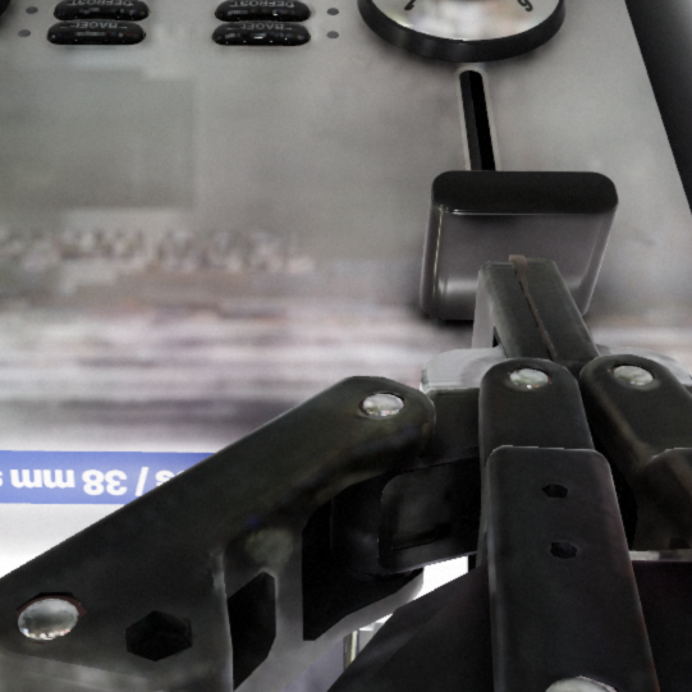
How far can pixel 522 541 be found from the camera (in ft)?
0.301

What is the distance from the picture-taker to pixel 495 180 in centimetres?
17.9

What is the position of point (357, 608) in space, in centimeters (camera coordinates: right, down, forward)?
(0.1, 3.1, 12.3)

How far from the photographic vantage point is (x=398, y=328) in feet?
0.642

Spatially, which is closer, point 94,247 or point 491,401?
point 491,401

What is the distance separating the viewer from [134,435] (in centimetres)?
19.0

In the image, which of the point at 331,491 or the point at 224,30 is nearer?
the point at 331,491

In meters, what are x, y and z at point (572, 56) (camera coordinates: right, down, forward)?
(0.053, -0.068, 0.252)

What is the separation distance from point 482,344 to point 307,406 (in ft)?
0.163

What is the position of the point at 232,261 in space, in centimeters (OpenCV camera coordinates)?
(-2.2, -1.6, 20.5)

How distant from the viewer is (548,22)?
25.4 cm

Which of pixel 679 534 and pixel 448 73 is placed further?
pixel 448 73

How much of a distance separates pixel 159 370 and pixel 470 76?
4.64 inches

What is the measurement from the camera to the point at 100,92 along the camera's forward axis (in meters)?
0.241

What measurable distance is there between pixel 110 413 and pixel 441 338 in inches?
2.46

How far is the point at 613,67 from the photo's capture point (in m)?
0.250

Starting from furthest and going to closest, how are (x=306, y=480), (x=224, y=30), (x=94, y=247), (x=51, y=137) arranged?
(x=224, y=30), (x=51, y=137), (x=94, y=247), (x=306, y=480)

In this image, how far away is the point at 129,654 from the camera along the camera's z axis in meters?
0.084

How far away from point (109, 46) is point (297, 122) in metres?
0.054

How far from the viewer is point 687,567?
0.101 metres

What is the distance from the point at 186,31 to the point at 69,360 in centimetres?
10.3

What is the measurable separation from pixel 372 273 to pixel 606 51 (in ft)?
0.308

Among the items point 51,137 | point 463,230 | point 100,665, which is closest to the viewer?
point 100,665
